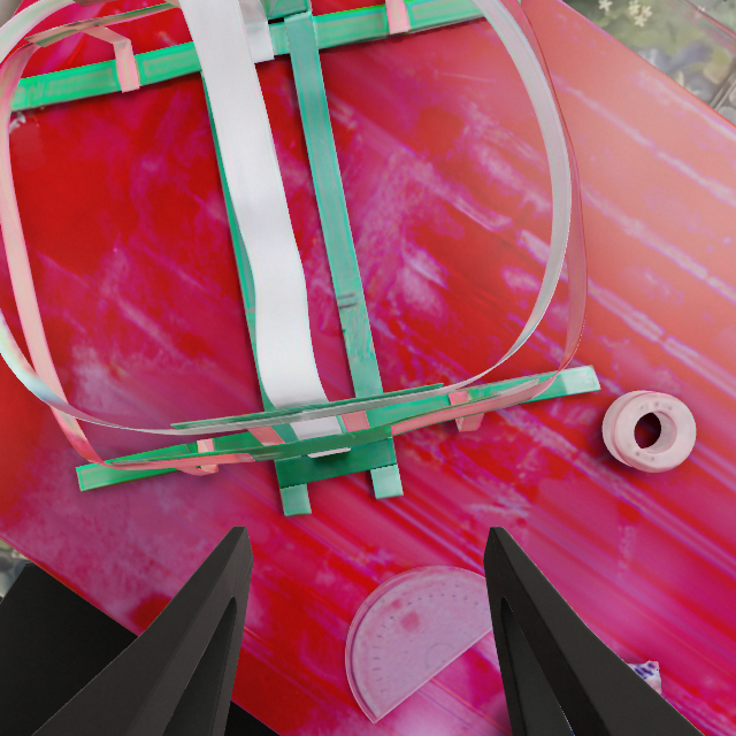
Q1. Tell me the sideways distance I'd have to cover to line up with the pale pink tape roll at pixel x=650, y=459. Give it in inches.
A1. 5.8 inches right.

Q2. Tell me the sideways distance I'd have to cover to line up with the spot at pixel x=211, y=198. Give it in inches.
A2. 3.4 inches left.

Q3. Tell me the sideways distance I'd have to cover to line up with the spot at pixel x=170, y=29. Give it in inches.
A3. 4.3 inches left.

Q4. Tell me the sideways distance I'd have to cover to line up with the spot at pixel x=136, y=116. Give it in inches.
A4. 5.1 inches left.

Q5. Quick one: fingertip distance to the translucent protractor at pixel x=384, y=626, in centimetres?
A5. 17.2 centimetres.

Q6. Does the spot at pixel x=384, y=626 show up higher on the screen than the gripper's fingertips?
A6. No.

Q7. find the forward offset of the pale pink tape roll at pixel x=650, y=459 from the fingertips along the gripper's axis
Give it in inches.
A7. 3.9 inches.

